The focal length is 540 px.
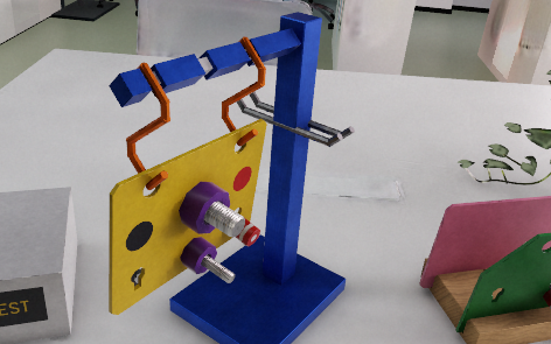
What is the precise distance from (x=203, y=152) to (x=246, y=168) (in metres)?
0.075

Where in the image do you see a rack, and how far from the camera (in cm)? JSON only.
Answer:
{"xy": [509, 334], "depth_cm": 56.4}

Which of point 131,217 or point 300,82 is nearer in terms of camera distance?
point 131,217

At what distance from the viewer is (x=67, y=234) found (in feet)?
1.917

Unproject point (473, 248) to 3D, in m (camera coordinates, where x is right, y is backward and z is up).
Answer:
(0.230, -0.618, -0.090)

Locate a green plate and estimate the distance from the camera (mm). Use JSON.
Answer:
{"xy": [539, 271], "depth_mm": 547}

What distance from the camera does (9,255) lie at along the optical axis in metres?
0.540

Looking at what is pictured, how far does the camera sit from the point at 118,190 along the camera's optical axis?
1.249 feet

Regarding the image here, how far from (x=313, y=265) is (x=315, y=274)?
1.7 centimetres

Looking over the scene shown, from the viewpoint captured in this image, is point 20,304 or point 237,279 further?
point 237,279

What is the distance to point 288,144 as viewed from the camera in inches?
20.90

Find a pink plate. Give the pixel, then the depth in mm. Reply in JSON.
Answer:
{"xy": [480, 240], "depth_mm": 611}

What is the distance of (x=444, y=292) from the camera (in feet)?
2.018

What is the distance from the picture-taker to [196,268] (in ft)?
1.578

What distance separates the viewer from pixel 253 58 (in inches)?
16.96

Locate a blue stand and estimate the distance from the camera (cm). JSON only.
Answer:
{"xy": [256, 320], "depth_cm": 56.8}

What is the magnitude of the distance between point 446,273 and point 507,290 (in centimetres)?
8.8

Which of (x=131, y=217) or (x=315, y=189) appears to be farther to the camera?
(x=315, y=189)

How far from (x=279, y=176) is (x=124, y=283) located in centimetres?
18.9

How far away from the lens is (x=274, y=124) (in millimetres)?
532

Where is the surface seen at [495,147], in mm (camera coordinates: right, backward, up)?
(351, -838, 39)
